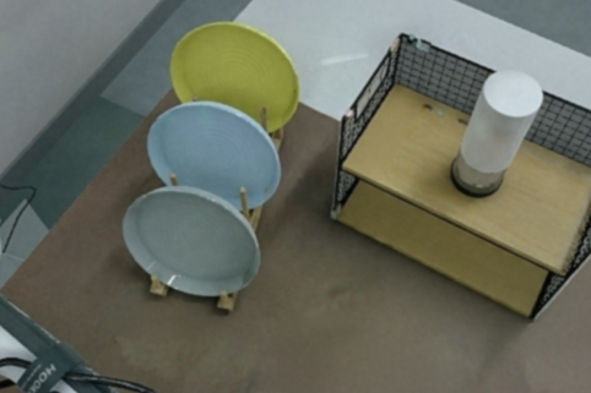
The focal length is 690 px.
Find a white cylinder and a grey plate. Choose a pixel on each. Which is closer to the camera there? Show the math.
White cylinder: at (507, 98), depth ≈ 71.3 cm
Grey plate: at (171, 225), depth ≈ 89.6 cm
Comparison: 71.3 < 89.6
Answer: white cylinder
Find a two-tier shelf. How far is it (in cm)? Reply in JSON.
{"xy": [556, 165], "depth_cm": 87.7}
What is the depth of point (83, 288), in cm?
97.6
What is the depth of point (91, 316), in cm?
95.4
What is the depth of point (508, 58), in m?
1.173
